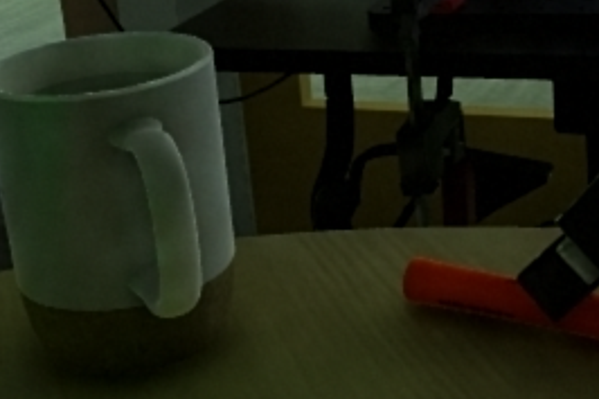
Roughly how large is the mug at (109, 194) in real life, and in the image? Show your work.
Actual size ≈ 13.8 cm
Opposite edges: (92, 36), (130, 373)
Size in the image = sqrt((130 - 92)^2 + (373 - 36)^2) = 339 px
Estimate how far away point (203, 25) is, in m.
0.96
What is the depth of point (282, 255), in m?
0.62
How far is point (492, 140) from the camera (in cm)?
222.8
